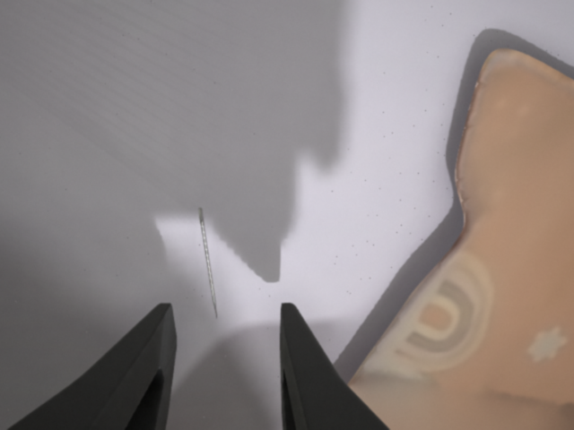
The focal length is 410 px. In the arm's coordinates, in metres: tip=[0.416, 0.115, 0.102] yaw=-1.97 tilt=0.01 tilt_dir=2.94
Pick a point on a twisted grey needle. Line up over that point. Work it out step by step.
Twisted grey needle: pixel (208, 266)
Where the gripper would land: (230, 286)
Error right in the image ≈ -0.006 m
Error up in the image ≈ 0.008 m
Image right, in the arm's axes = (cos(yaw), sin(yaw)) = (cos(-1.97), sin(-1.97)) = (-0.389, -0.921)
Image up, in the arm's axes = (-sin(yaw), cos(yaw)) = (0.921, -0.389)
Move = error right · image right + error up · image up = -0.006 · (-0.389, -0.921) + 0.008 · (0.921, -0.389) = (0.010, 0.002) m
Target = tip + move = (0.416, 0.115) + (0.010, 0.002) = (0.426, 0.117) m
Length of the move = √(0.010² + 0.002²) = 0.010 m
Lined up to begin with (within 0.02 m)? 0.010 < 0.02, so yes
